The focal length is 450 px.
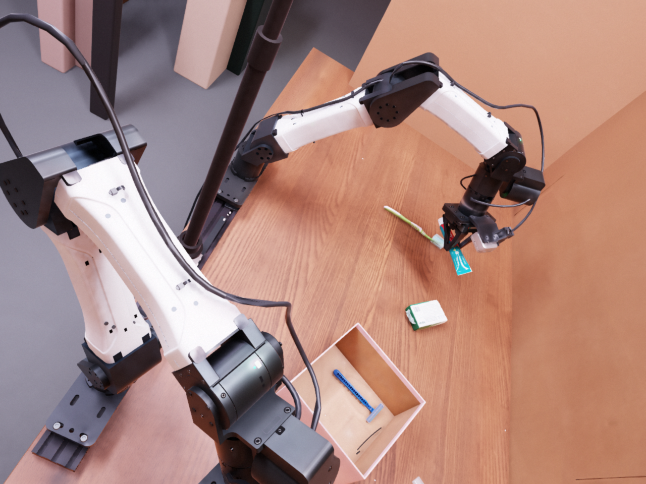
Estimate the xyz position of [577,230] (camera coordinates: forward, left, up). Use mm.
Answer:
(1116, -629, 28)

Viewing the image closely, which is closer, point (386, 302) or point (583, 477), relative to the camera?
point (583, 477)

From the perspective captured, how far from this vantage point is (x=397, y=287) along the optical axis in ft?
3.478

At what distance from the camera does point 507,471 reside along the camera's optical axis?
3.002 ft

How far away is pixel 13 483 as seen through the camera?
594 millimetres

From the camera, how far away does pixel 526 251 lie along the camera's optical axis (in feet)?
4.133

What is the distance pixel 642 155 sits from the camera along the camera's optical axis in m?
1.051

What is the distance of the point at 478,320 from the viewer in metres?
1.111

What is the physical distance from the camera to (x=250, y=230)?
0.971 meters

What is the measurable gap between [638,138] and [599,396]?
0.649m

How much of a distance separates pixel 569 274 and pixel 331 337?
0.594m

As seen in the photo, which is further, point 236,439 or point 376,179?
point 376,179

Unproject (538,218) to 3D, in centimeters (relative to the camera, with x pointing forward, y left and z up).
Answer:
(128.9, -61.4, 6.8)

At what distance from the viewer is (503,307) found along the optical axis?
117.6 centimetres

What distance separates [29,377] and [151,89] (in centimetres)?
136.0

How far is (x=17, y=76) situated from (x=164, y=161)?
66.1 centimetres

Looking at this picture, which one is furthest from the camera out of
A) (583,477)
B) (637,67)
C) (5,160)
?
(5,160)

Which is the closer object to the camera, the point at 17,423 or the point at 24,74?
the point at 17,423

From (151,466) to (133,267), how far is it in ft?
1.462

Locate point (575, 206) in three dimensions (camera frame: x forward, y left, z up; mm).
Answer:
(1172, -654, 92)

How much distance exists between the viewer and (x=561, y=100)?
123.8 centimetres

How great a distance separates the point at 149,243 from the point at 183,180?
160.7 centimetres

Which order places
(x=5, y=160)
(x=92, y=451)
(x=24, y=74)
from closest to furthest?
(x=92, y=451), (x=5, y=160), (x=24, y=74)
